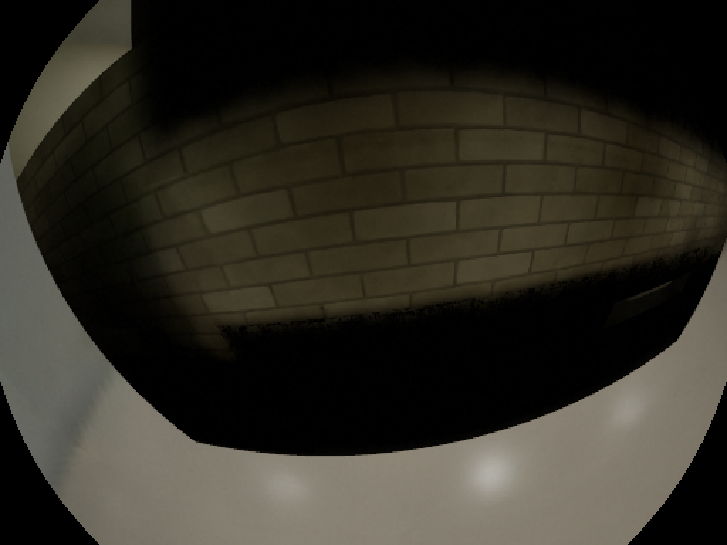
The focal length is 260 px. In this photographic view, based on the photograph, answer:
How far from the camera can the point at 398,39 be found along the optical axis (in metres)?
0.314

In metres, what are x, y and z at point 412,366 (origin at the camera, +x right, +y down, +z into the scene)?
(0.149, 0.286, 0.748)

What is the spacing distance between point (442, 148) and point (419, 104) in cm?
9.1

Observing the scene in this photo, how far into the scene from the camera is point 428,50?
12.76 inches

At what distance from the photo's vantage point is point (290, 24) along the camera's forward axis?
29.0 centimetres

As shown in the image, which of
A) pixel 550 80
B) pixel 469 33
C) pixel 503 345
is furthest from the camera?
pixel 503 345

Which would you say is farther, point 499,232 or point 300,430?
point 300,430

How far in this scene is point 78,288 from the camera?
0.566 metres

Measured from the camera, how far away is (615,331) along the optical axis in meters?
0.768

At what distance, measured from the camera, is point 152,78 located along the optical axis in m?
0.299

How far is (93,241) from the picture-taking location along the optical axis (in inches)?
18.79

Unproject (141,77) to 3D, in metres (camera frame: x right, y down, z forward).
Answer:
(-0.463, -0.407, 0.289)

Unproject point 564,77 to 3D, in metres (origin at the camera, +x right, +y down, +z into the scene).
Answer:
(0.419, -0.407, 0.318)

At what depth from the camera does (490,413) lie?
100.1cm

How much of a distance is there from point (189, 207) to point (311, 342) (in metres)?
0.456

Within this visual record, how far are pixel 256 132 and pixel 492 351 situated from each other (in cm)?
85.1

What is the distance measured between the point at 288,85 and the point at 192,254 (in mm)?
425

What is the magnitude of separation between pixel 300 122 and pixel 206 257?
36.5 centimetres

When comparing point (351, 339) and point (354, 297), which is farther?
point (351, 339)

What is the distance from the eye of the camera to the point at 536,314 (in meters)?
0.658

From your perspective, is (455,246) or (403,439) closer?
(455,246)

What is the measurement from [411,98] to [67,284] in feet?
4.352

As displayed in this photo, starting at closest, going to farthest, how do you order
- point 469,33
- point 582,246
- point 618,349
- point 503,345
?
point 469,33, point 582,246, point 503,345, point 618,349
